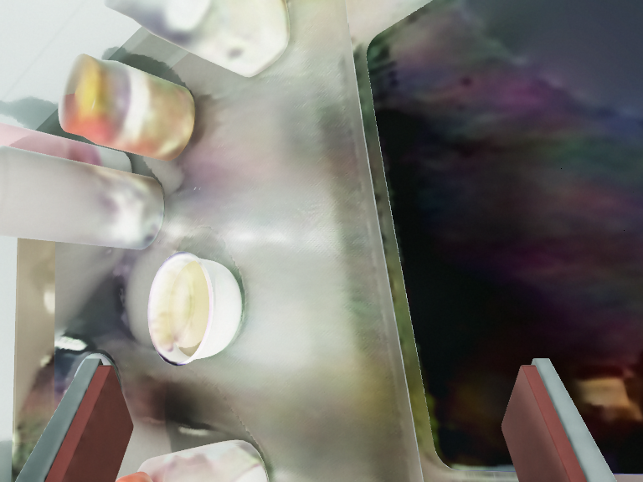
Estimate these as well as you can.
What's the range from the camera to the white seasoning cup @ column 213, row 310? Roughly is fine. 49cm
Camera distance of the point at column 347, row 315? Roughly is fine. 45cm
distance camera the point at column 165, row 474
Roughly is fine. 44cm
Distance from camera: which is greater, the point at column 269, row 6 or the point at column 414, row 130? the point at column 269, row 6
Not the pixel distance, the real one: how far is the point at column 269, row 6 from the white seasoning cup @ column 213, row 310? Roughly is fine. 31cm
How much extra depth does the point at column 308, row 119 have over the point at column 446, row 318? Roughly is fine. 14cm
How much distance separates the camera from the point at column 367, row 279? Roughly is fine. 44cm
